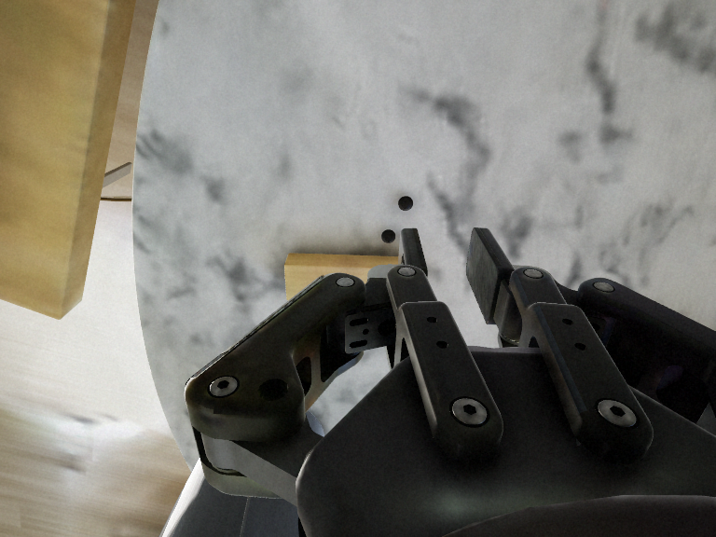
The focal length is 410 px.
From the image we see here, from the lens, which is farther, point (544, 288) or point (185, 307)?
point (185, 307)

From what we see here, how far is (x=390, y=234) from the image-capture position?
225 mm

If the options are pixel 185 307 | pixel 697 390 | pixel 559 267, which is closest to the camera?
pixel 697 390

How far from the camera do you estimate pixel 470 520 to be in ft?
0.201

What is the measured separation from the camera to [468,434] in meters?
0.067

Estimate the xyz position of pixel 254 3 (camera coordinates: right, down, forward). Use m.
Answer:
(-0.045, -0.115, 0.179)

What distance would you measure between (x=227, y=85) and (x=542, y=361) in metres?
0.181

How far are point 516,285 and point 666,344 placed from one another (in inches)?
1.48

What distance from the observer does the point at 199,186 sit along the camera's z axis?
0.219m

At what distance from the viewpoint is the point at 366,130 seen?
203 millimetres

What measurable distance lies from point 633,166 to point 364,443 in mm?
210

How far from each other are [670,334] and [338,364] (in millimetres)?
85

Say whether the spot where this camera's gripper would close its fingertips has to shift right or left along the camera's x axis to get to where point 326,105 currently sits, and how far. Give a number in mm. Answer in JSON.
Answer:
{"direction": "left", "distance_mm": 49}

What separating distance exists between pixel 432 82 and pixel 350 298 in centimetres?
12.9

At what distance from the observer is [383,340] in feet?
0.408

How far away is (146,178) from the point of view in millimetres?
218

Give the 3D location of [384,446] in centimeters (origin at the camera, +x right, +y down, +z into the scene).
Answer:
(0.5, 3.1, 7.2)

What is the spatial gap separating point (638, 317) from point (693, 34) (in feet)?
0.511

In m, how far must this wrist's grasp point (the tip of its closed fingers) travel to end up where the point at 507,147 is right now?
0.076

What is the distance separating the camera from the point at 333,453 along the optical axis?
0.071m

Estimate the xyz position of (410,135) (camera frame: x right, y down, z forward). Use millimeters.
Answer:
(26, -66, 204)

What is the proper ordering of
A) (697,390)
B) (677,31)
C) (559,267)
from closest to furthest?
(697,390) < (677,31) < (559,267)

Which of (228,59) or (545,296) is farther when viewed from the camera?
(228,59)

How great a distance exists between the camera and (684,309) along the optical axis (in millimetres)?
248

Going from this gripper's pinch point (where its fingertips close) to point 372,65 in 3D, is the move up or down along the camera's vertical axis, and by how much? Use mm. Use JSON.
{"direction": "up", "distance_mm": 85}

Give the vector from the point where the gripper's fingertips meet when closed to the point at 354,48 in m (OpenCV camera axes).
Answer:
(-0.036, -0.092, 0.018)

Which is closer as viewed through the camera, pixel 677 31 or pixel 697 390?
pixel 697 390
